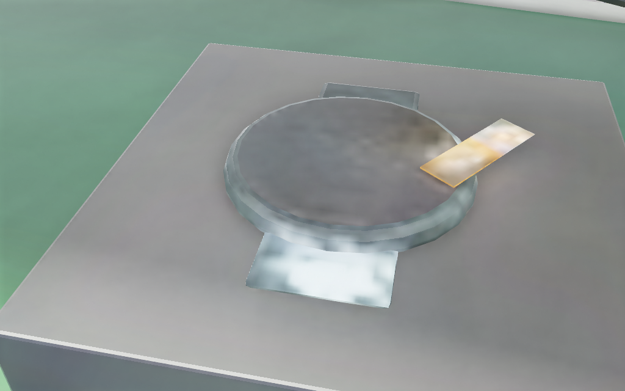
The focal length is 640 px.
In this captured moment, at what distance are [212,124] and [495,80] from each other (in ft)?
0.203

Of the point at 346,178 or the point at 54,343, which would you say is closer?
the point at 54,343

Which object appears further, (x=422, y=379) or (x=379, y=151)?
(x=379, y=151)

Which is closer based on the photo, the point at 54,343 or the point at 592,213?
the point at 54,343

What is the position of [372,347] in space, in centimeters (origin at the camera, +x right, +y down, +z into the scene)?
(0.7, 1.9, 8.0)

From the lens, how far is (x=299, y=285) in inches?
3.46

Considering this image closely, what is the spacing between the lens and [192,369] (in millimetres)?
78

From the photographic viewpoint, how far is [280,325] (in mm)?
83

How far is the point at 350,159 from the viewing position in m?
0.107

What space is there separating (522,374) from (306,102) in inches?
2.57

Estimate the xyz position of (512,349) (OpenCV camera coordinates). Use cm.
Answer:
(2.5, 1.9, 8.0)

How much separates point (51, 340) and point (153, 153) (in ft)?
0.140

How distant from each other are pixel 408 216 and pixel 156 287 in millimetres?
38

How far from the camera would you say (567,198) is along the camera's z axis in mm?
105

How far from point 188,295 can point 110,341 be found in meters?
0.012

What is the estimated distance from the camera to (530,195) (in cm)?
10.6

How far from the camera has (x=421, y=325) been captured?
83 millimetres

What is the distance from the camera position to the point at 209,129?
0.121 meters

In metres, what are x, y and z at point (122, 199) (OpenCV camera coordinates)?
(-0.031, 0.001, 0.103)

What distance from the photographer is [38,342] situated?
3.18 inches
